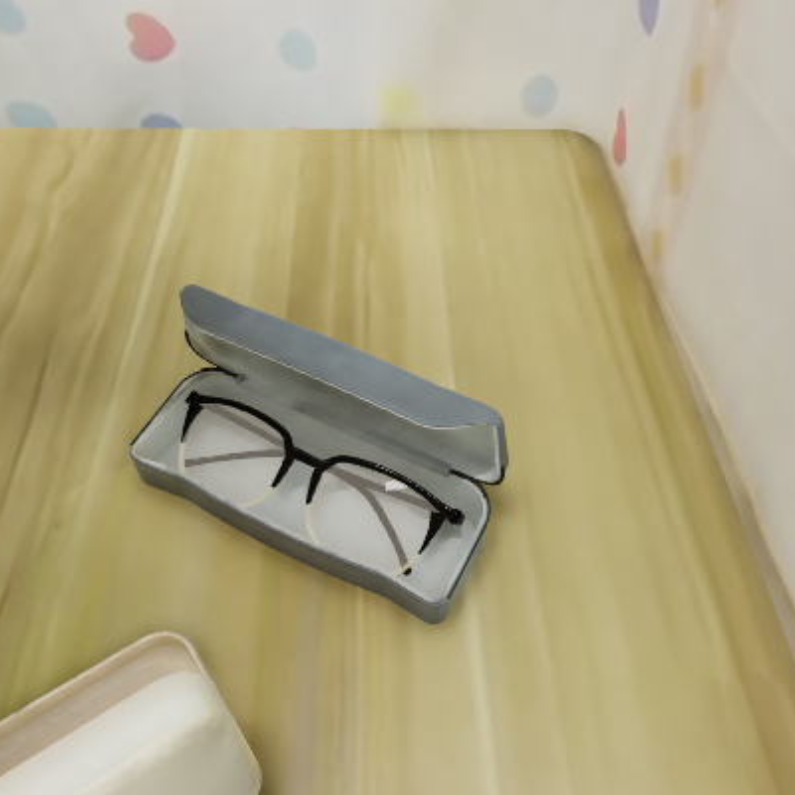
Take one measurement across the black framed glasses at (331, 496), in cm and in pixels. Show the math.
True size ≈ 13.0 cm
Edges: (182, 430), (431, 540)
Apparent size = √((431 - 182)² + (540 - 430)²) = 272 px
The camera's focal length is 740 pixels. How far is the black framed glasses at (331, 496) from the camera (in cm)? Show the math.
Distance from the camera = focal length × true size / apparent size = 740 × 13.0 / 272 = 35.4 cm
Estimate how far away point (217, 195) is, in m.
0.492
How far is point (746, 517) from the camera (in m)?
0.388
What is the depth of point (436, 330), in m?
0.425
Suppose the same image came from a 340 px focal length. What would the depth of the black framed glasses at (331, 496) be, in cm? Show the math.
Distance from the camera = focal length × true size / apparent size = 340 × 13.0 / 272 = 16.2 cm
